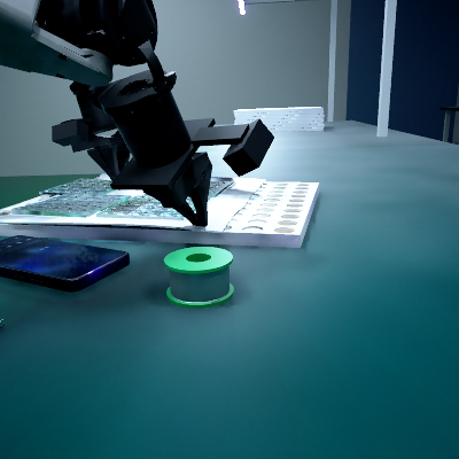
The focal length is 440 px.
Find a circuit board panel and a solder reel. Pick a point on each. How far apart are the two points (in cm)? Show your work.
Circuit board panel: at (68, 187), depth ≈ 71.8 cm
Solder reel: at (187, 275), depth ≈ 32.2 cm
Gap in the image plane ≈ 24.7 cm
Depth gap = 71.8 − 32.2 = 39.6 cm
Straight-line distance = √(gap in the image plane² + depth gap²) = √(24.7² + 39.6²) = 46.7 cm
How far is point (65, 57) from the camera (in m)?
0.312
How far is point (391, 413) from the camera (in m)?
0.210
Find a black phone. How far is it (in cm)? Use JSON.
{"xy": [65, 275], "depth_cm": 36.5}
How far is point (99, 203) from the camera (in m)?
0.596
